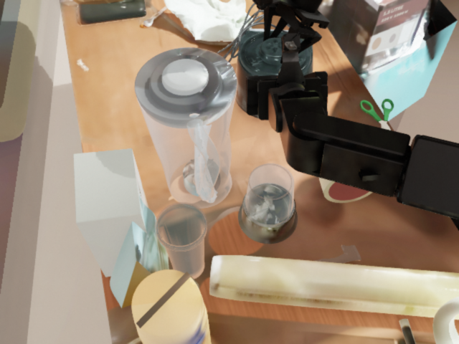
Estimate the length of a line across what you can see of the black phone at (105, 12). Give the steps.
True size ~ 15.5 cm
Edge pixels: (79, 14), (146, 9)
Size in pixels = sqrt((146 - 79)**2 + (14 - 9)**2) = 67 px
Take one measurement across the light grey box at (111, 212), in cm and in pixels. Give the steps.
True size ~ 16.3 cm
Edge pixels: (106, 150), (116, 259)
Size in pixels = sqrt((116 - 106)**2 + (259 - 150)**2) = 109 px
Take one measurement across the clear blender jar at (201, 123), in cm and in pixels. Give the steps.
True size ~ 12.5 cm
Edge pixels: (152, 141), (232, 113)
Size in pixels = sqrt((232 - 152)**2 + (141 - 113)**2) = 85 px
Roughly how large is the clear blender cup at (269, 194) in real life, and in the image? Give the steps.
True size ~ 10.1 cm
Edge pixels: (269, 163), (269, 227)
Size in pixels = 227 - 163 = 64 px
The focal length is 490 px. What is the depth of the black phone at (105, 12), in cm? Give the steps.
Depth = focal length * true size / size in pixels = 490 * 15.5 / 67 = 113.4 cm
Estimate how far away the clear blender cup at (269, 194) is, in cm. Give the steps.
Depth = focal length * true size / size in pixels = 490 * 10.1 / 64 = 77.3 cm
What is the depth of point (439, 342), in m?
0.63
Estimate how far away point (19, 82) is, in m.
1.88
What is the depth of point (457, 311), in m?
0.57
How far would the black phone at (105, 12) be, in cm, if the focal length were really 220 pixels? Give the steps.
Depth = focal length * true size / size in pixels = 220 * 15.5 / 67 = 50.9 cm
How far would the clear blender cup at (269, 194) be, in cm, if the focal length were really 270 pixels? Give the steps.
Depth = focal length * true size / size in pixels = 270 * 10.1 / 64 = 42.6 cm
